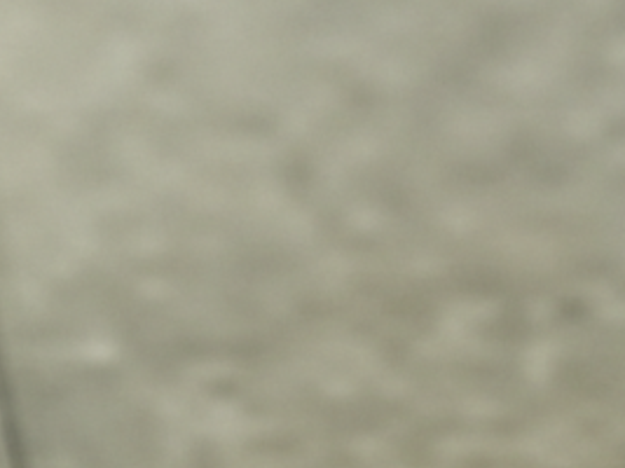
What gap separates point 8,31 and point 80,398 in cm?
2.4

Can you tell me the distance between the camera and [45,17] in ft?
0.240

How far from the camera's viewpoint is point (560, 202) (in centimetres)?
7.8

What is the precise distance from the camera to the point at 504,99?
0.075 metres

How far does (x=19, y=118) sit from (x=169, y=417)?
2.1 centimetres

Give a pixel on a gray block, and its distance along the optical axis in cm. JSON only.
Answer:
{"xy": [207, 307], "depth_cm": 8.4}

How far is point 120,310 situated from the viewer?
84 millimetres

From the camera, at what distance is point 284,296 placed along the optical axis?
0.083 m

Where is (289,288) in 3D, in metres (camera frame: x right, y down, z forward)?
(-0.001, 0.003, 0.083)

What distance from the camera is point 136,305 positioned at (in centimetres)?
8.4

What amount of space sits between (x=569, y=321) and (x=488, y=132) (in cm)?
1.3

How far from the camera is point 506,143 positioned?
7.6cm

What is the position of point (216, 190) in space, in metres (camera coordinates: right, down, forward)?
(-0.005, -0.002, 0.079)

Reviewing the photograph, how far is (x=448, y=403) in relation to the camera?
8.8 cm
